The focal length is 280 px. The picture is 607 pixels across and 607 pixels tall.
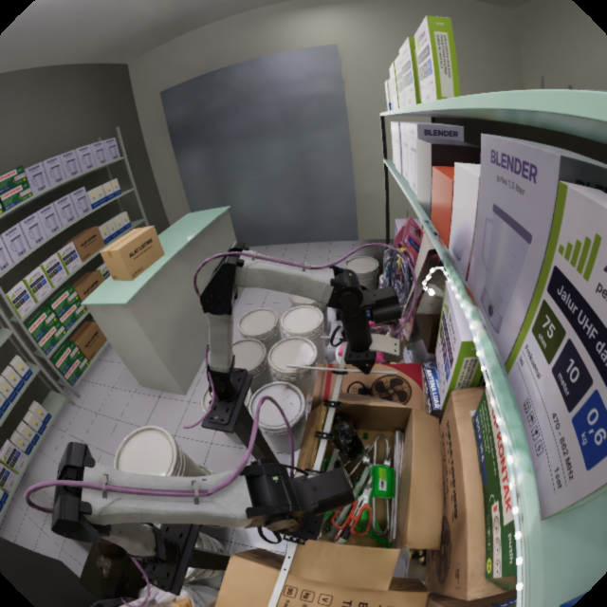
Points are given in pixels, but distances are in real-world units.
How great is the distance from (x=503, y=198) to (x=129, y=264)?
6.271ft

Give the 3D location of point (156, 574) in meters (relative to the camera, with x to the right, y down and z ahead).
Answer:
(-0.322, 0.595, 0.343)

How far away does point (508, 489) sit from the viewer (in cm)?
22.7

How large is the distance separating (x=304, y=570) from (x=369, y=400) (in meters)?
0.45

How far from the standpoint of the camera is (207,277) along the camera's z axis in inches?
91.53

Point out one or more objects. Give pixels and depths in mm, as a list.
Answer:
- shelf box (468,152): 571 mm
- kitchen appliance carton (510,196): 262 mm
- red handled scissors (365,498): 533 mm

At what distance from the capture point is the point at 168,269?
5.930 ft

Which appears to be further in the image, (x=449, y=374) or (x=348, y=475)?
(x=348, y=475)

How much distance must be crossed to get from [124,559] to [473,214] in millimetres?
1745

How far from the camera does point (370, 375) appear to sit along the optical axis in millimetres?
865

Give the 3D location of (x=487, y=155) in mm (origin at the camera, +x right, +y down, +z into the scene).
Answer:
(265, -214, 302)

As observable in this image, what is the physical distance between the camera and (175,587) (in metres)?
0.34

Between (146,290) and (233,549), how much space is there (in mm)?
1617

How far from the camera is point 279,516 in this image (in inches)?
9.69

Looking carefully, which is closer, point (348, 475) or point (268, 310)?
point (348, 475)

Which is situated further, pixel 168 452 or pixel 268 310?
pixel 268 310

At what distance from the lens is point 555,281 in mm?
191

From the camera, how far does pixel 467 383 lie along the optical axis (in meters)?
0.53
